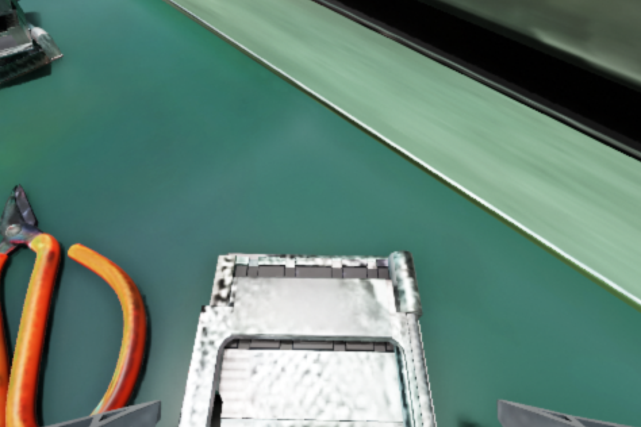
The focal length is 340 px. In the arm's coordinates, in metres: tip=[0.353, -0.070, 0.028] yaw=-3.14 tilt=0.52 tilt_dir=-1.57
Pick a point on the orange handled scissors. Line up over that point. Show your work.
Orange handled scissors: pixel (14, 404)
Spot straight below the gripper: (324, 416)
Gap right in the image ≈ -0.097 m
Gap up in the image ≈ 0.002 m
Image right, in the arm's axes = (cos(yaw), sin(yaw)) = (cos(-3.14), sin(-3.14)) = (-1.000, -0.002)
Image up, in the arm's axes = (-sin(yaw), cos(yaw)) = (0.002, -1.000)
Move = gap right × image right + gap up × image up = -0.097 × (-1.000, -0.002) + 0.002 × (0.002, -1.000) = (0.097, -0.002) m
Target = tip + move = (0.353, -0.070) + (0.097, -0.002) = (0.450, -0.072) m
Distance to move = √(0.097² + (-0.002)²) = 0.097 m
Lined up before moving (within 0.02 m)? 0.097 ≥ 0.02, so no
